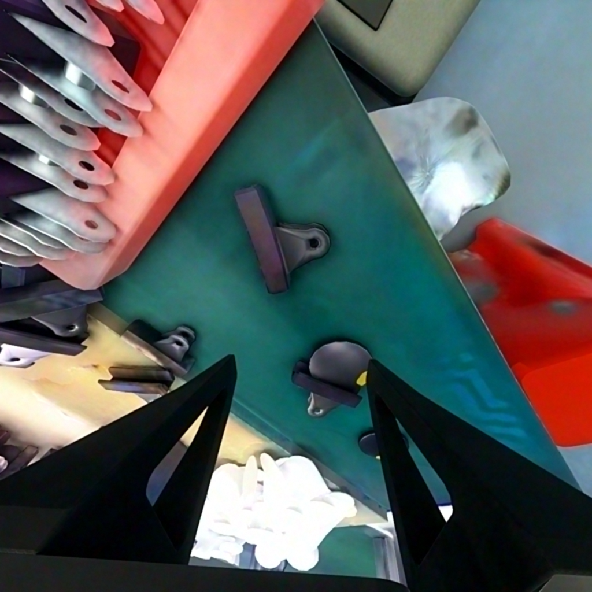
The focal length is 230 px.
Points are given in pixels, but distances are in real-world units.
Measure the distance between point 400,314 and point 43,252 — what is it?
0.202 m

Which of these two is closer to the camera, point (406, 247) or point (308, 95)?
point (308, 95)

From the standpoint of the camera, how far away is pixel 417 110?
0.431 metres

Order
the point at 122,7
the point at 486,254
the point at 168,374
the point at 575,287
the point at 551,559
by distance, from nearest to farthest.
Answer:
the point at 551,559 → the point at 122,7 → the point at 168,374 → the point at 575,287 → the point at 486,254

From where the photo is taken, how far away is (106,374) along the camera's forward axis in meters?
0.222

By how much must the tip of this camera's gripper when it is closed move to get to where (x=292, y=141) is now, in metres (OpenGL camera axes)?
(-0.004, 0.111, -0.003)

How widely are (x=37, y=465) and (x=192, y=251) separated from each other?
0.129 metres

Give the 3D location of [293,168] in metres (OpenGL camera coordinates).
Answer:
(-0.001, 0.067, -0.122)

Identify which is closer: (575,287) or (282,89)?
(282,89)

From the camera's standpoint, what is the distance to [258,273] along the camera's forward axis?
0.158 meters

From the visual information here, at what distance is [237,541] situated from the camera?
0.447m

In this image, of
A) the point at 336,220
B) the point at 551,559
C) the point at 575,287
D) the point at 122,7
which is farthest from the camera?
the point at 575,287

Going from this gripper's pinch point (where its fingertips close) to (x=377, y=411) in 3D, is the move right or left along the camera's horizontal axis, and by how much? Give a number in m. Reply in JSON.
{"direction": "right", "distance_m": 0.031}

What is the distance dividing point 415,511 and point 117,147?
0.672ft

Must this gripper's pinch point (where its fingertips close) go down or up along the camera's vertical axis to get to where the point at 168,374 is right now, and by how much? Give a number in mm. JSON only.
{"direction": "down", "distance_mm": 32}

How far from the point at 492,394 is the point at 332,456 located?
0.612ft

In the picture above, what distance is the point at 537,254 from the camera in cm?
55.9

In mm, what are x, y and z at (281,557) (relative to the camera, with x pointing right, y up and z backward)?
(-22, -408, -365)

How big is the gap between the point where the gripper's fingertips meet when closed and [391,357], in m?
0.104

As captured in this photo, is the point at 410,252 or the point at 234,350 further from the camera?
the point at 234,350

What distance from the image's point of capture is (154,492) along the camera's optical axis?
0.763 ft

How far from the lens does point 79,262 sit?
0.130 meters

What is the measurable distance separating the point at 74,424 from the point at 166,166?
0.361 meters

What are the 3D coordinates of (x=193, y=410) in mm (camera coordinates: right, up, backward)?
(-32, -36, -73)

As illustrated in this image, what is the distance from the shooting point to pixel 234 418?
23.7 centimetres

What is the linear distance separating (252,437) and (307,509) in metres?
0.141

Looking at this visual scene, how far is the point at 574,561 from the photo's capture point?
0.032 metres
